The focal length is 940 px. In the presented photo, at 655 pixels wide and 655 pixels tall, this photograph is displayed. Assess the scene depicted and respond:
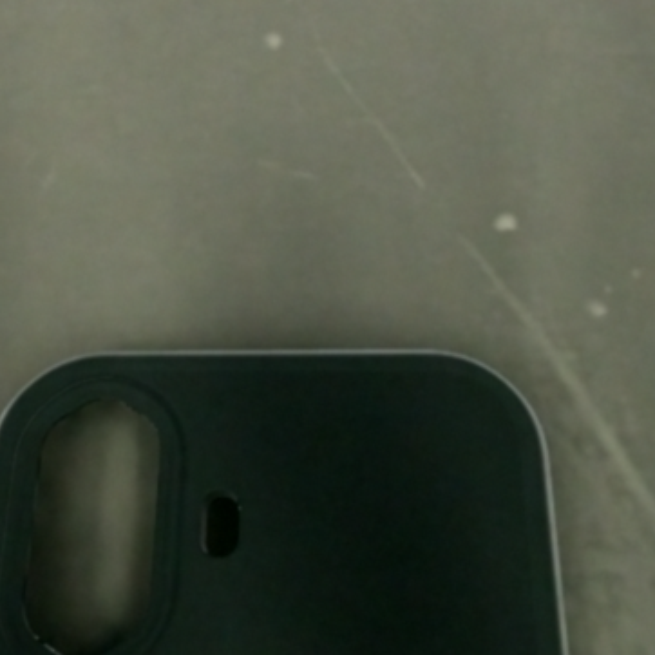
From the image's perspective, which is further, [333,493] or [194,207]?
[194,207]

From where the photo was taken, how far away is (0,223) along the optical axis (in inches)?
6.09

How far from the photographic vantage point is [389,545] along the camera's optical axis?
0.122 metres

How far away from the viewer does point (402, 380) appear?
130mm

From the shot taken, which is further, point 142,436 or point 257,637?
point 142,436

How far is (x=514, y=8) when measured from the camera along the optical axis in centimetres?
17.1

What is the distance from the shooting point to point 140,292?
15.0 cm

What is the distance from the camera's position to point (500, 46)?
167 mm

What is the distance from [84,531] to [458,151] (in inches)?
3.37

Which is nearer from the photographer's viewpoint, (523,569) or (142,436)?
(523,569)

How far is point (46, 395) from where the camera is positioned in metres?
0.129

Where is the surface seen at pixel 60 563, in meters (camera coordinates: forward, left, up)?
(0.134, 0.038, -0.034)

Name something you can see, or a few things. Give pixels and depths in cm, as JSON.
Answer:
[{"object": "black phone case", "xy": [377, 505], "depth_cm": 12.4}]

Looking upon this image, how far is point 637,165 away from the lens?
0.158 metres

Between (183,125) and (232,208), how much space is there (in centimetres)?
1.9

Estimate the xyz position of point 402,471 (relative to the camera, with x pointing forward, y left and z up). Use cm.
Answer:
(12.5, -1.0, -1.9)

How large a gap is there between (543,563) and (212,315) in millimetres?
62

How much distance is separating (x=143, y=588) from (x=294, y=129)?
0.259 ft
